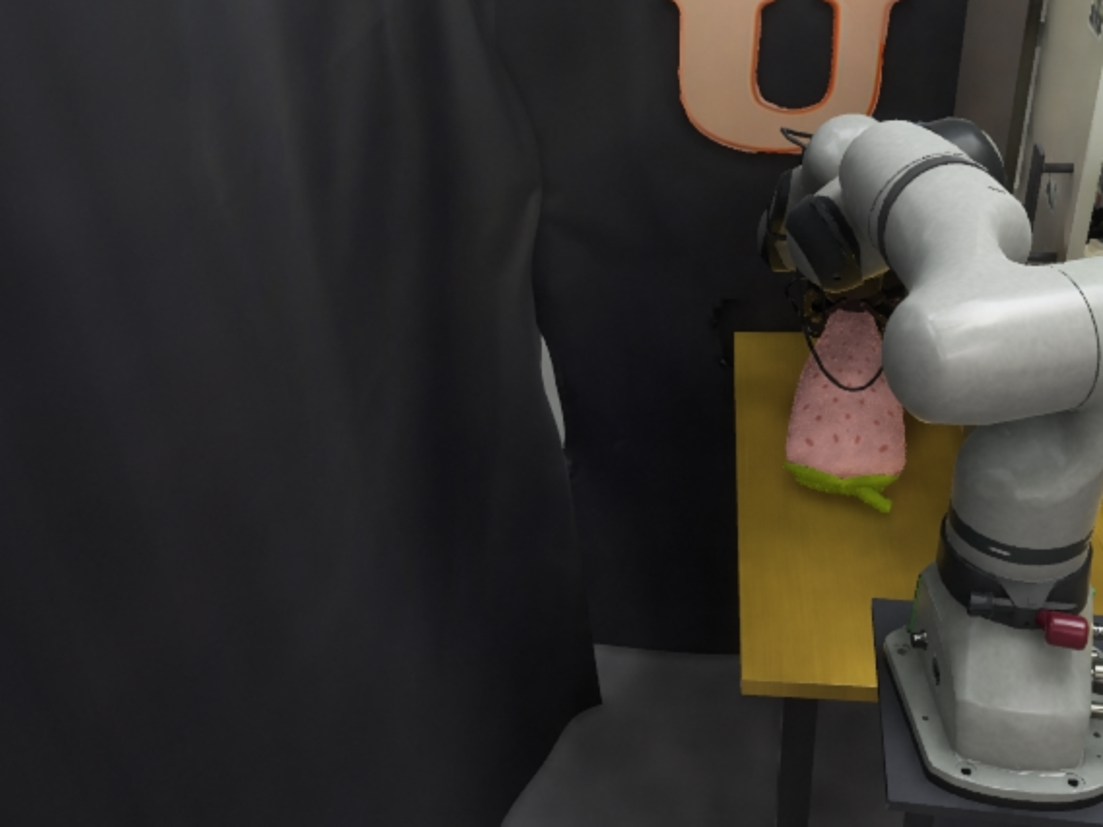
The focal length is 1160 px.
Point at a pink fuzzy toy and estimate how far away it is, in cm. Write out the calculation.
Location: (843, 435)
Edge pixels: (790, 419), (904, 446)
Apparent size = sqrt((904 - 790)^2 + (446 - 419)^2) = 117 px
Actual size: about 15.5 cm
Depth = focal length * actual size / apparent size = 1160 * 15.5 / 117 = 153.7 cm
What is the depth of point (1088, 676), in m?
0.928
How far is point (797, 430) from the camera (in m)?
1.601
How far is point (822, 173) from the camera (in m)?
1.219
